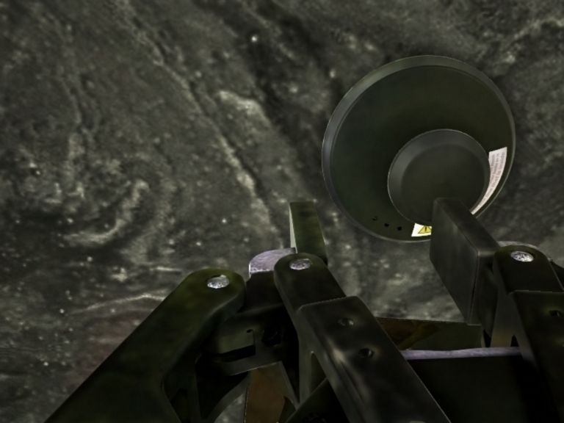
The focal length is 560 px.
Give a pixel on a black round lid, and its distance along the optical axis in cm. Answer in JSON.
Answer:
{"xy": [402, 142], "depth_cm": 22.1}

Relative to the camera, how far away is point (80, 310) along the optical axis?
0.273 meters

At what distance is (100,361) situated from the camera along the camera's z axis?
0.285 meters

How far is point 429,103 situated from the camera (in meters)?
0.215

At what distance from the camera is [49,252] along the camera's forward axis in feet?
0.852

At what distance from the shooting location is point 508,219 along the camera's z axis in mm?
261

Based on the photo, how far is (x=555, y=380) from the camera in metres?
0.083

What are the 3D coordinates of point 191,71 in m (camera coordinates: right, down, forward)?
(-0.037, -0.058, 0.229)

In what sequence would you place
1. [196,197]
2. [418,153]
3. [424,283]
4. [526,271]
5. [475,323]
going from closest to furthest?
[526,271], [475,323], [418,153], [196,197], [424,283]

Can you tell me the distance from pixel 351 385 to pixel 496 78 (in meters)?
0.190

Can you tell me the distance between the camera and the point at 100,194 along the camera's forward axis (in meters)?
0.249

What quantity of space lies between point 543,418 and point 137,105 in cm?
19.6

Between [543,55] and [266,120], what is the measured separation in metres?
0.118

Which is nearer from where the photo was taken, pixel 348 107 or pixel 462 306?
pixel 462 306

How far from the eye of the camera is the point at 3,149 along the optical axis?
23.9 centimetres

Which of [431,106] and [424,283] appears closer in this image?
[431,106]

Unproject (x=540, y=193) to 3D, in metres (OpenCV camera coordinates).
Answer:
(0.119, -0.008, 0.256)

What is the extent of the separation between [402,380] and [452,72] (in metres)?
0.161
